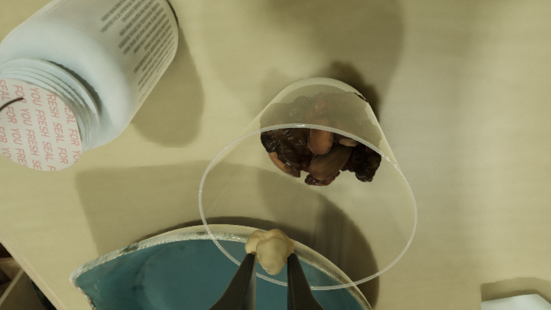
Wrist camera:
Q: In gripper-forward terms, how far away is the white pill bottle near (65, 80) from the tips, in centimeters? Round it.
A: ~2 centimeters
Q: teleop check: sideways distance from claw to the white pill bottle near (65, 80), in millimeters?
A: left by 68 millimeters
